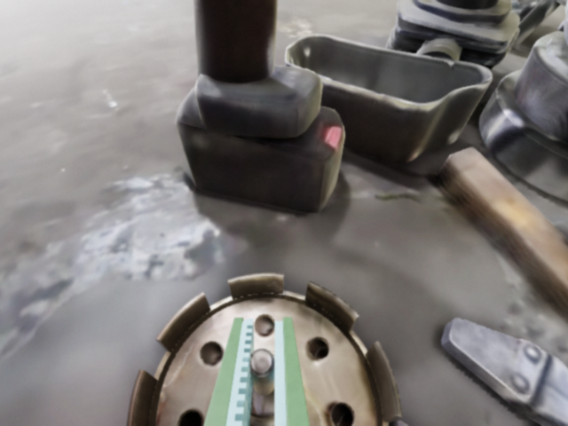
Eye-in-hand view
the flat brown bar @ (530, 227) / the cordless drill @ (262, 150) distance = 205 millimetres
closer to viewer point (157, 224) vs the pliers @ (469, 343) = the pliers @ (469, 343)
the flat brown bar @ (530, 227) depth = 237 millimetres
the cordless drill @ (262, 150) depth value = 226 millimetres
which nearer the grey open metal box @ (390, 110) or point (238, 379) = point (238, 379)
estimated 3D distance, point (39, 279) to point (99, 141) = 156 millimetres
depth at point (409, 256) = 244 millimetres
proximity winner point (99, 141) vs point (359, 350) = point (359, 350)
